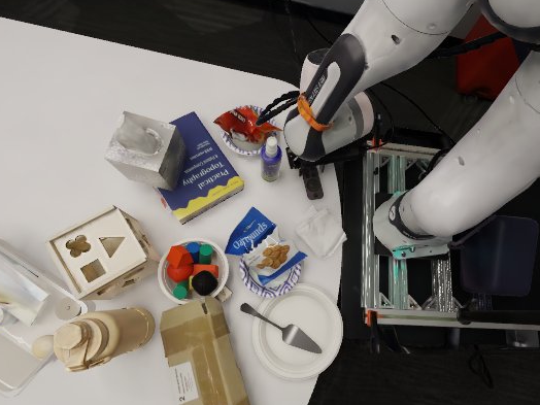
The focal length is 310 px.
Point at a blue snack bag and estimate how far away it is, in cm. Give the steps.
Pixel: (256, 234)
Edge pixels: (235, 227), (287, 269)
Size in the image = √((287 - 235)² + (269 - 227)²) = 67 px
True size ≈ 16.7 cm
Depth = focal length · true size / size in the image = 310 · 16.7 / 67 = 77.3 cm
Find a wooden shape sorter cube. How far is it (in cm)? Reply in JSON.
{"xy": [106, 254], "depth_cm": 63.6}
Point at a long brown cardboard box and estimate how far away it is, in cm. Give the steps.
Pixel: (204, 340)
Edge pixels: (173, 386), (238, 368)
Size in the image = √((238 - 173)² + (386 - 368)²) = 67 px
True size ≈ 14.2 cm
Depth = focal length · true size / size in the image = 310 · 14.2 / 67 = 65.7 cm
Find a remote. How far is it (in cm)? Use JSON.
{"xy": [311, 191], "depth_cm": 87.4}
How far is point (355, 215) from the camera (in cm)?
88.5
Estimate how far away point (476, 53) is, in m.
1.73
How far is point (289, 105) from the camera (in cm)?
53.2
